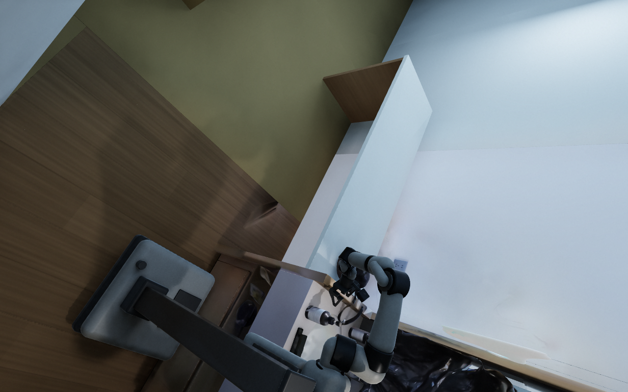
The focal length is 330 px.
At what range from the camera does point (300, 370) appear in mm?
991

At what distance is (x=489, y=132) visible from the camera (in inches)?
83.88

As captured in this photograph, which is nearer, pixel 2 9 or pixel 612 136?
pixel 2 9

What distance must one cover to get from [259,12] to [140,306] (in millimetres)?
1912

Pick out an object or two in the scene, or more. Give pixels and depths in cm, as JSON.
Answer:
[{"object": "dark pump bottle", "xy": [314, 316], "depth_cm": 140.9}]

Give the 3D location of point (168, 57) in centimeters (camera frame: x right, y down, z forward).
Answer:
(-78.8, -74.8, 178.9)

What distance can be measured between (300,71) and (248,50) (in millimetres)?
477

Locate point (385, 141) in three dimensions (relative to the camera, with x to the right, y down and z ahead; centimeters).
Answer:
(44.5, -33.6, 205.5)

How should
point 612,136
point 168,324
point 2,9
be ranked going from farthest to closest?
point 612,136 > point 168,324 > point 2,9

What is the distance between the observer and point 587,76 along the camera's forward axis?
6.491 ft

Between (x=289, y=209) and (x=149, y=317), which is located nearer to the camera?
(x=149, y=317)

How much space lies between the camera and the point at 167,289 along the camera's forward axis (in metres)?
1.568

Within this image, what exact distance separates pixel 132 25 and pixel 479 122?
6.964 ft

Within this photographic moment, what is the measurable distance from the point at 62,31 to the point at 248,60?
0.999 m

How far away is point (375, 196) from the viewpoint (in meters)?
2.002

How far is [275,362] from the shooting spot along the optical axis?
91.2 cm

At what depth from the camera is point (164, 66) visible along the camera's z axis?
1777 mm

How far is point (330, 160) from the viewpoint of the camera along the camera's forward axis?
2.841 m
